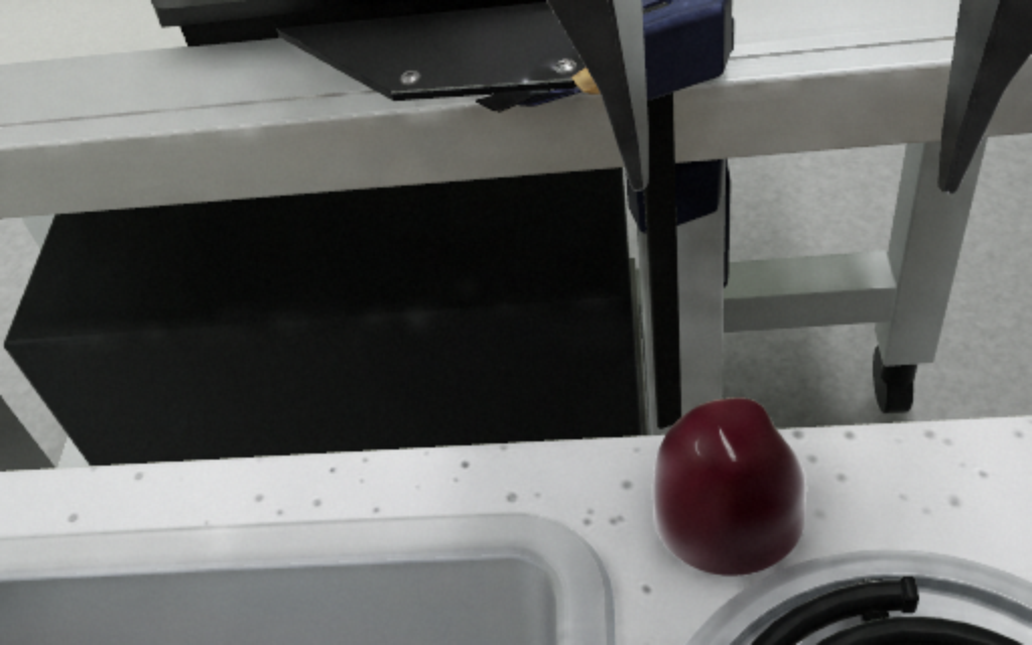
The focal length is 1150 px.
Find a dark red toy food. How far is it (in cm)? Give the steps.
Location: (706, 468)
Opposite edges: (729, 397), (729, 575)
Size in the image = 575 - 397 = 178 px
Physical size: about 4.9 cm
Depth = focal length * physical size / size in the image = 1150 * 4.9 / 178 = 31.7 cm
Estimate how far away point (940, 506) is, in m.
0.32
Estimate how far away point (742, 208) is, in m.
1.17
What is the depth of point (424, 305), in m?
0.59
